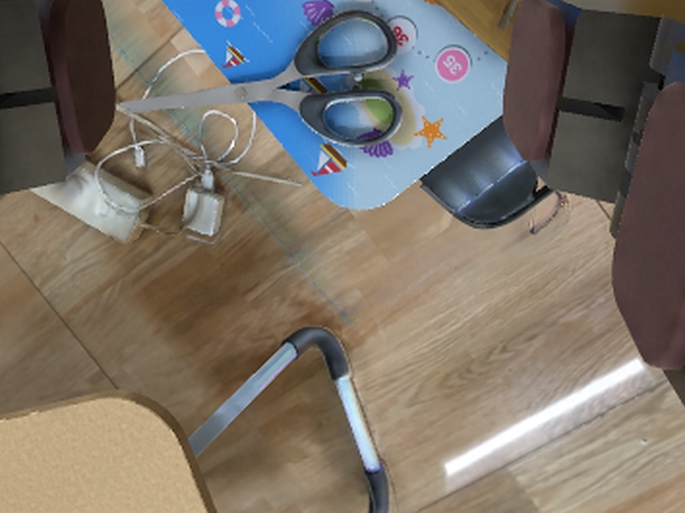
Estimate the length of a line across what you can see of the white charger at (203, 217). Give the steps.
Physical size ≈ 4.5 cm
Edges: (201, 231), (208, 193)
Apparent size = √((208 − 201)² + (231 − 193)²) = 39 px
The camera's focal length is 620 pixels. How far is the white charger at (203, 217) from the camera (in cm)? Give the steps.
Distance = focal length × physical size ÷ apparent size = 620 × 4.5 ÷ 39 = 71.5 cm
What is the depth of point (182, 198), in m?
0.729
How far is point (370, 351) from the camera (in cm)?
72.1
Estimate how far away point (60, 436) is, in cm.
50.6
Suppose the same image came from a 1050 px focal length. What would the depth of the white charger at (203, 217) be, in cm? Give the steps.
Distance = focal length × physical size ÷ apparent size = 1050 × 4.5 ÷ 39 = 121.2 cm
